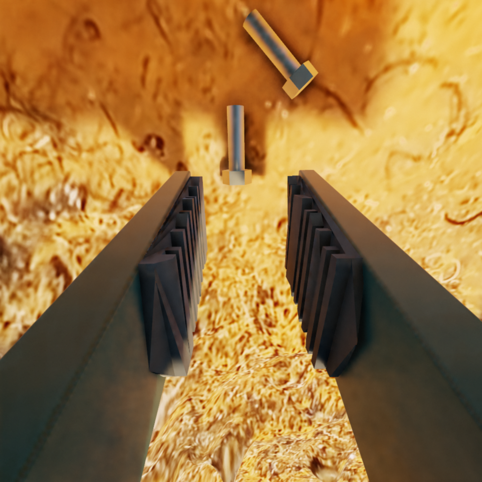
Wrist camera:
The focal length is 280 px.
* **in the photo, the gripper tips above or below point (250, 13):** Below.
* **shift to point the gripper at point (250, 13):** 0 in right and 2 in up.
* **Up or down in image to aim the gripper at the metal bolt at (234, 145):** Up.
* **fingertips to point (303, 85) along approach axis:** 1 in.
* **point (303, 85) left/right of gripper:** Right.
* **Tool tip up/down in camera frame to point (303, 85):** Up.
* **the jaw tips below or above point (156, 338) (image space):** Above.
